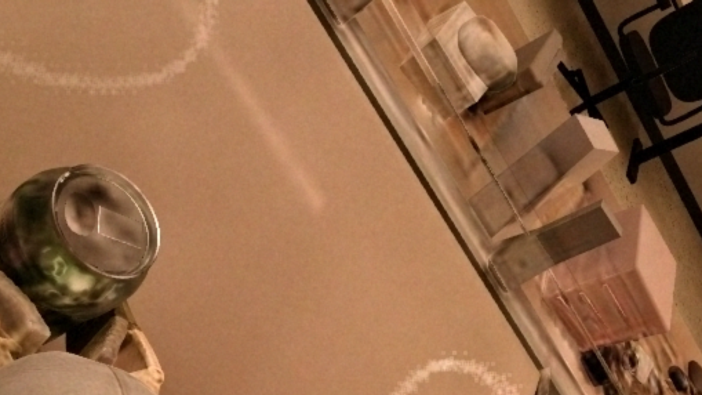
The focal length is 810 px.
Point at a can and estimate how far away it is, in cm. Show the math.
Position in the image: (91, 213)
Endpoints: (34, 174), (116, 306)
Size in pixels = √((116 − 34)² + (306 − 174)²) = 155 px
Physical size ≈ 6.6 cm
Depth = focal length × physical size / size in pixels = 810 × 6.6 / 155 = 34.5 cm
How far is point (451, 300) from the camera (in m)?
0.85
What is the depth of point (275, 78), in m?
0.73
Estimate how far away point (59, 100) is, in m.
0.52
